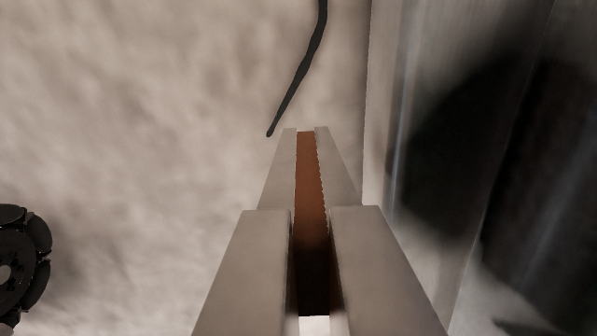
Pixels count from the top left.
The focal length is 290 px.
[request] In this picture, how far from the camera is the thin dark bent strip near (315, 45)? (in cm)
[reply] That's 25.8cm.
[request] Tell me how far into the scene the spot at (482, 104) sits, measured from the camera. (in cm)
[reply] That's 19.0cm.
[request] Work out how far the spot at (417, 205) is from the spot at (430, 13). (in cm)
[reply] Around 13.7cm.
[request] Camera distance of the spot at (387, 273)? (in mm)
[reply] About 26mm from the camera.
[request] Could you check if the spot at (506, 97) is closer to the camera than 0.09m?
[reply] No.
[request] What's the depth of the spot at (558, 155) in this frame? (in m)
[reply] Looks like 0.153m.
